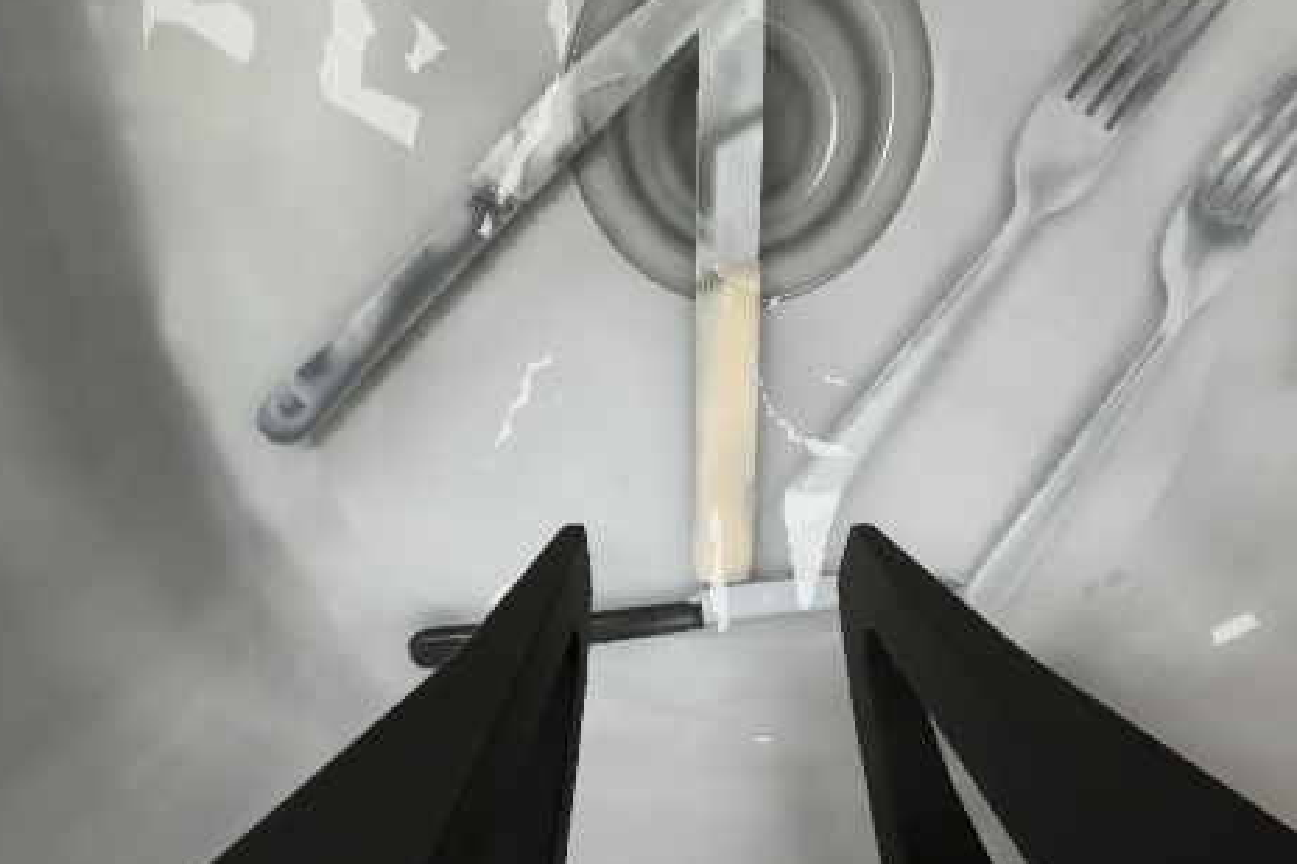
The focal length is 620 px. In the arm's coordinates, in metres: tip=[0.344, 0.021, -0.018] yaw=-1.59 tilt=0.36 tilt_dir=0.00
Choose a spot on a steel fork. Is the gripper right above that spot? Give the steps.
Steel fork: pixel (1197, 286)
Spot straight below the gripper: (699, 427)
Gap right in the image ≈ 0.138 m
Gap up in the image ≈ 0.036 m
Image right, in the arm's axes = (cos(yaw), sin(yaw)) = (cos(-1.59), sin(-1.59)) = (-0.019, -1.000)
Image up, in the arm's axes = (-sin(yaw), cos(yaw)) = (1.000, -0.019)
Move = gap right · image right + gap up · image up = 0.138 · (-0.019, -1.000) + 0.036 · (1.000, -0.019) = (0.033, -0.139) m
New position = tip + move = (0.344, 0.021) + (0.033, -0.139) = (0.377, -0.118) m
Length of the move = √(0.033² + (-0.139)²) = 0.143 m
Lined up (within 0.02 m)? 0.143 ≥ 0.02, so no
